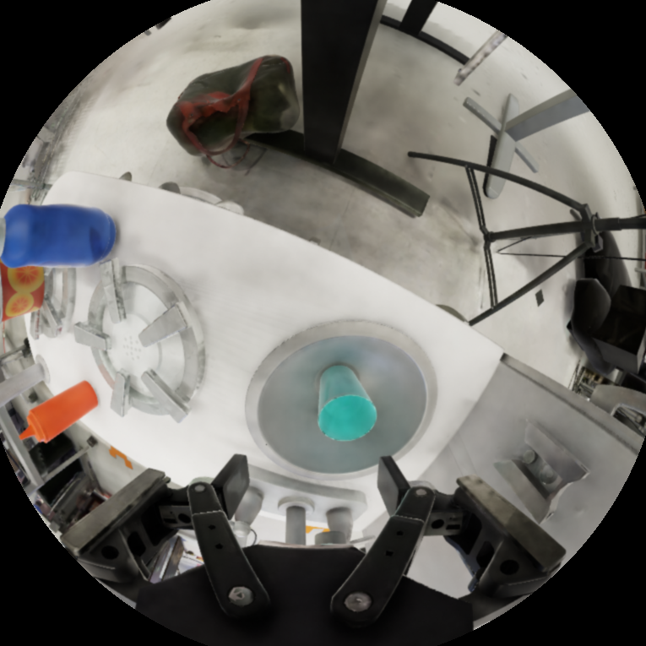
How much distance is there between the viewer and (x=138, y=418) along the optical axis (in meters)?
0.176

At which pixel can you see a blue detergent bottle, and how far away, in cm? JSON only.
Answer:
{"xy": [71, 248], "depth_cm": 8.8}

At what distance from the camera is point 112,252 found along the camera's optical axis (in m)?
0.138

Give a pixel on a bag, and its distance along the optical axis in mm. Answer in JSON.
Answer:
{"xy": [221, 113], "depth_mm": 289}

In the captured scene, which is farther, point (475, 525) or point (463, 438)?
point (463, 438)

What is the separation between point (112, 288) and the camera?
122 mm

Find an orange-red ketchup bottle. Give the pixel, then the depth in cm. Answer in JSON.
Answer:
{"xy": [78, 397], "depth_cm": 13.9}

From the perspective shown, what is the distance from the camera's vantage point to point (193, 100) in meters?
0.288

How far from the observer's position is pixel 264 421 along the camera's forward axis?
0.621 feet

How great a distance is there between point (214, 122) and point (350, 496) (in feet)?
2.005

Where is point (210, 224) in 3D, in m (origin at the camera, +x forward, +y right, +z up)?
(0.142, -0.079, 0.069)

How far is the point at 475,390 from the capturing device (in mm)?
188

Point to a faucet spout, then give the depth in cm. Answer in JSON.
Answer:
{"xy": [299, 537], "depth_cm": 14.7}

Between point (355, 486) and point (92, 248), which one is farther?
point (355, 486)

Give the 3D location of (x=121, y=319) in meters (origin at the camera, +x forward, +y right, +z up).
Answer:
(0.130, -0.150, 0.003)

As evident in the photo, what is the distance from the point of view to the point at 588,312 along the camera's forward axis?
52.6 centimetres

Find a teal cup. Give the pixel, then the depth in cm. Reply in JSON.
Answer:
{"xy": [338, 404], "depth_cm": 23.1}

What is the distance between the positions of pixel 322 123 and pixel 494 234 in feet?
1.658

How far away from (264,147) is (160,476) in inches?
26.72

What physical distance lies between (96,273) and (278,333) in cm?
18.3

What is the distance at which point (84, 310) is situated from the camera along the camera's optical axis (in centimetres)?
14.6

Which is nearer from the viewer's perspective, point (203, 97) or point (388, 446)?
point (388, 446)
